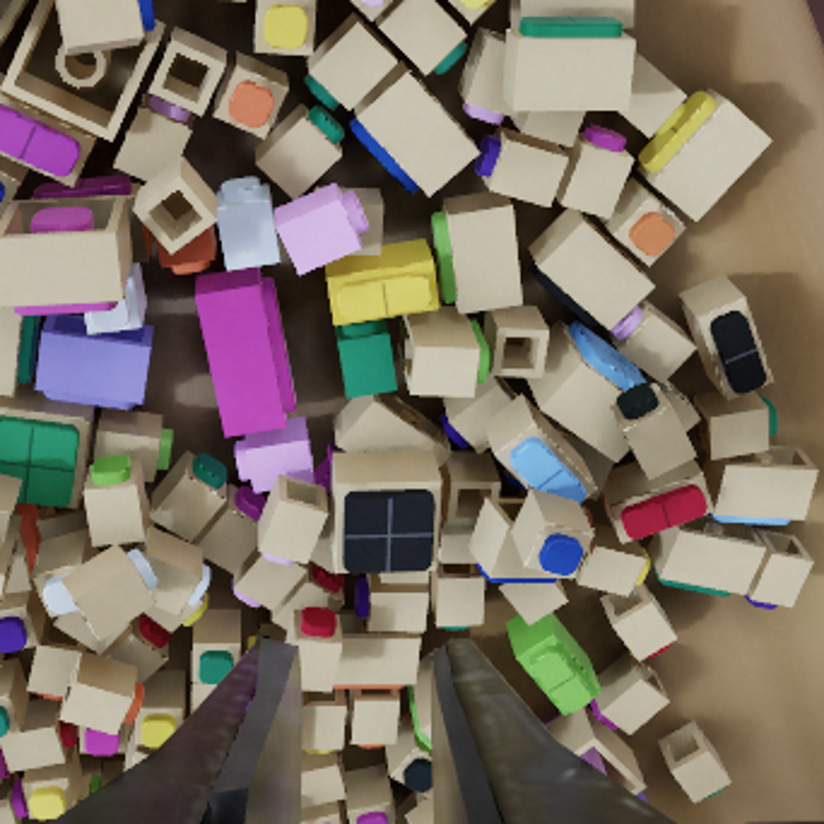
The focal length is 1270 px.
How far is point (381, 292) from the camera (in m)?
0.184
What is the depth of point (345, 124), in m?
0.186
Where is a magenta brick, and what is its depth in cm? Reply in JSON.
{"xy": [242, 292], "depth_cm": 18.5}
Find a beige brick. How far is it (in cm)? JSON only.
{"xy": [533, 68], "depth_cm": 16.8}
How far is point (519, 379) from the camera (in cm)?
20.5
